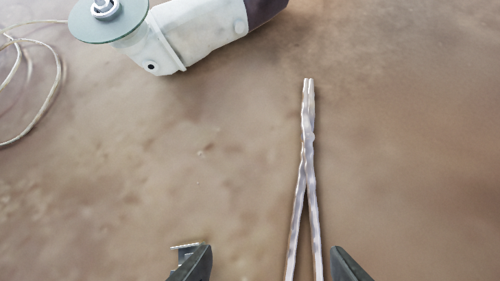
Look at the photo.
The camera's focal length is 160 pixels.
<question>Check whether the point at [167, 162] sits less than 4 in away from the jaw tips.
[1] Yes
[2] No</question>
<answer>[2] No</answer>
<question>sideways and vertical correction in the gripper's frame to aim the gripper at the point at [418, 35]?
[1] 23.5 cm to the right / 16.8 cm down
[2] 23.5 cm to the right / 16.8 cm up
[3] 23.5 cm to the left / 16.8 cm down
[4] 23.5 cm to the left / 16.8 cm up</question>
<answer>[2] 23.5 cm to the right / 16.8 cm up</answer>
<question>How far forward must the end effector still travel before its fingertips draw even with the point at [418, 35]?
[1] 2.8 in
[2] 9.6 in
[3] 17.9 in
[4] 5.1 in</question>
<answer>[2] 9.6 in</answer>
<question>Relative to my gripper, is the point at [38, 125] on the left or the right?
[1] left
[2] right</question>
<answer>[1] left</answer>
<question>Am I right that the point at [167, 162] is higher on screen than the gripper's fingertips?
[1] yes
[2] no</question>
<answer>[1] yes</answer>
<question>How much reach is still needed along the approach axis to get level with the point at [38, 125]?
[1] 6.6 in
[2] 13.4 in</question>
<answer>[1] 6.6 in</answer>
